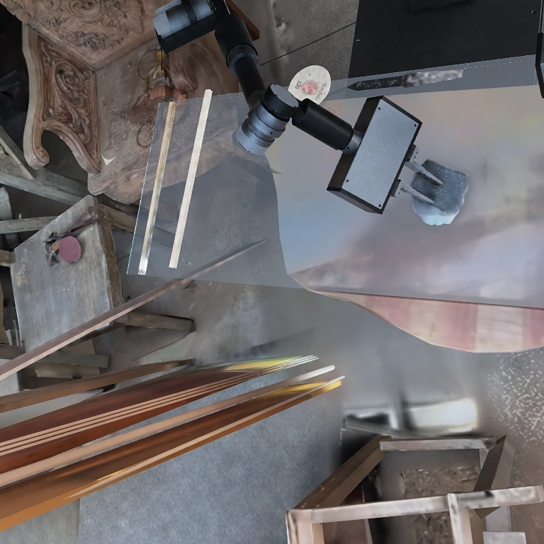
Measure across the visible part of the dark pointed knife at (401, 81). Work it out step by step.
Real span ≈ 19.7 cm
Opposite edges: (352, 89), (463, 71)
Apparent span = √((463 − 352)² + (89 − 71)²) = 112 px
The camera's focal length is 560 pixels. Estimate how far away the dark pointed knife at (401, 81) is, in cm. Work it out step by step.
Distance from the camera = focal length × real span ÷ apparent span = 560 × 19.7 ÷ 112 = 98.5 cm
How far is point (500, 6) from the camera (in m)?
1.440
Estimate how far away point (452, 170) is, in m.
0.907
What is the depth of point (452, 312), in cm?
86.9
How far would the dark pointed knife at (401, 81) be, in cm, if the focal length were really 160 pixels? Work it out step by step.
Distance from the camera = focal length × real span ÷ apparent span = 160 × 19.7 ÷ 112 = 28.1 cm
